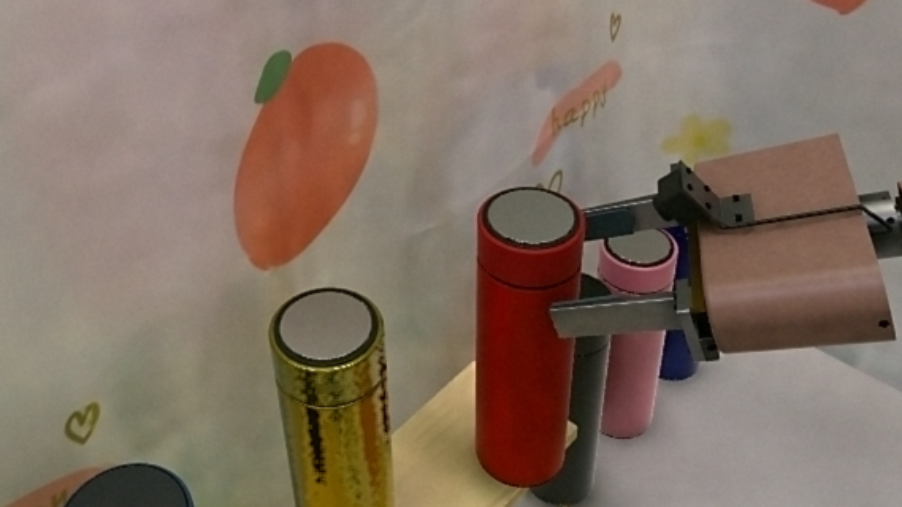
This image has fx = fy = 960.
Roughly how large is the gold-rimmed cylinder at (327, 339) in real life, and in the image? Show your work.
Real size ≈ 7.0 cm
Endpoints: (319, 288), (338, 406)
Apparent size = √((338 - 319)² + (406 - 288)²) = 120 px
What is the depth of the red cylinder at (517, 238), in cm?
56.7
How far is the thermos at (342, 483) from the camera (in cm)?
58.6
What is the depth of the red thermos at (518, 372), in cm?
63.0
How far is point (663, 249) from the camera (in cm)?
80.5
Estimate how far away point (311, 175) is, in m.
0.653
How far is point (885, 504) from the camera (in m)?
0.832
